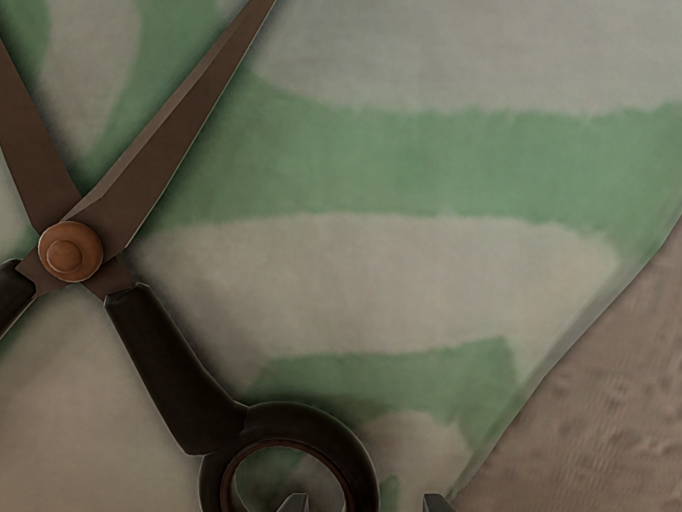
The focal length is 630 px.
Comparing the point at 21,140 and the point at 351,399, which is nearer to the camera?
the point at 21,140

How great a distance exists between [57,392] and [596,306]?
100mm

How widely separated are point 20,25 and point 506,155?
0.077 m

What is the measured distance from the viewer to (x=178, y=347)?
4.04 inches

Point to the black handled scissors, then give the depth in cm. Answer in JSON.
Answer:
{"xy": [96, 223], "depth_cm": 9.6}

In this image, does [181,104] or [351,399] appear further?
[351,399]

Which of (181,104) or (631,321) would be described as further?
(631,321)

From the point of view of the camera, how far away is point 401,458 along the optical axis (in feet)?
0.394

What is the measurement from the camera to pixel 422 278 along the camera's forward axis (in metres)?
0.108

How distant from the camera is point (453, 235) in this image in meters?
0.105

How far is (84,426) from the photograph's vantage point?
11.9 centimetres

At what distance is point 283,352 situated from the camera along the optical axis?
113 mm

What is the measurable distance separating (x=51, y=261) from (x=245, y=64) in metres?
0.042

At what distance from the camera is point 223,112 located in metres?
0.099

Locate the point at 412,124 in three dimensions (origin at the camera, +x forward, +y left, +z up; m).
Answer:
(0.099, -0.011, 0.021)

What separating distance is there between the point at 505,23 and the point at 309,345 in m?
0.061

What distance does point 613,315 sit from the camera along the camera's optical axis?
11.1cm

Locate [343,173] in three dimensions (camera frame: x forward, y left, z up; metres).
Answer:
(0.102, 0.000, 0.013)
